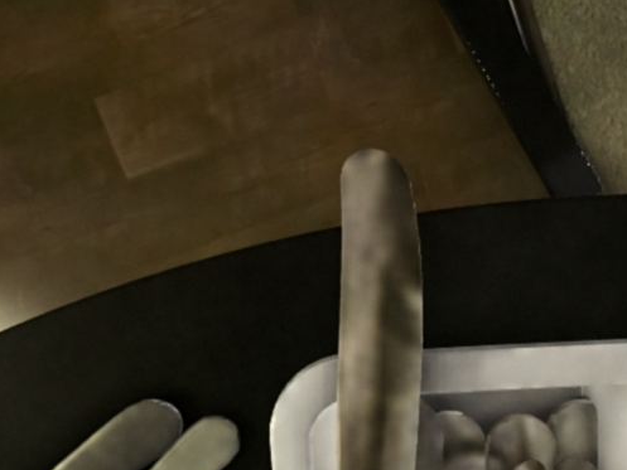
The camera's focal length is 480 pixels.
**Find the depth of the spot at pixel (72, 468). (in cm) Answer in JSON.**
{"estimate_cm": 14.6}

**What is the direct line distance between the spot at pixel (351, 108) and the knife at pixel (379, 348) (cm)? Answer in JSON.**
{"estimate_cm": 82.7}

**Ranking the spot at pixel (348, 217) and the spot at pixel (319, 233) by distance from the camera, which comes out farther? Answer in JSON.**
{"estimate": "spot at pixel (319, 233)"}

